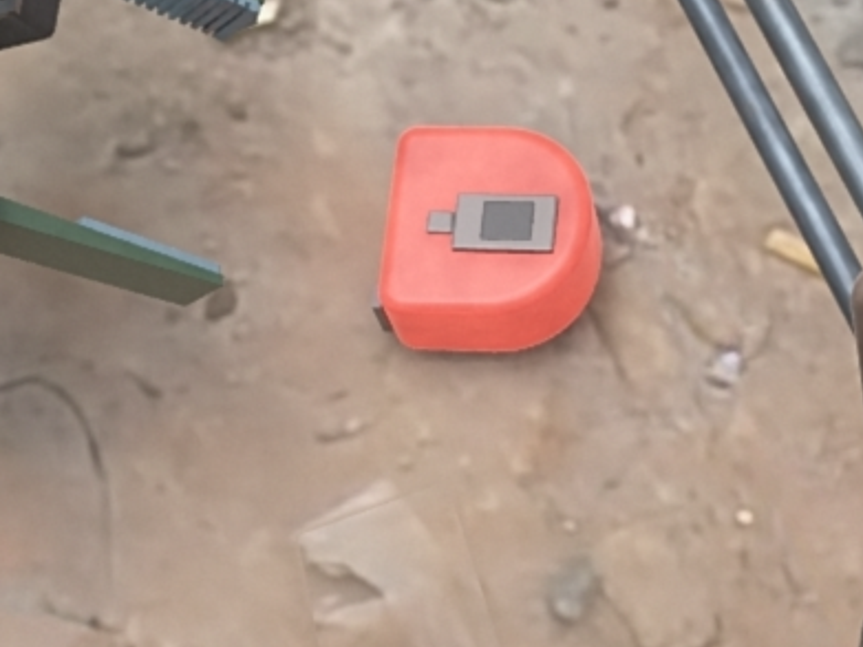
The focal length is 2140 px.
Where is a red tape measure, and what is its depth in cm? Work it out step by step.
Location: (480, 268)
Edges: (483, 350), (489, 128)
Size in the image = √((489 - 483)² + (350 - 128)²) = 222 px
Physical size ≈ 7.2 cm
Distance from the camera = focal length × physical size / size in the image = 2140 × 7.2 / 222 = 69.4 cm
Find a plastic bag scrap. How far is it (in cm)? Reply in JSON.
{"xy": [389, 581], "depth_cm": 68.5}
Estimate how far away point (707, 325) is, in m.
0.695
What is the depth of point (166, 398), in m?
0.719
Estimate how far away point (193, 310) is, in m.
0.731
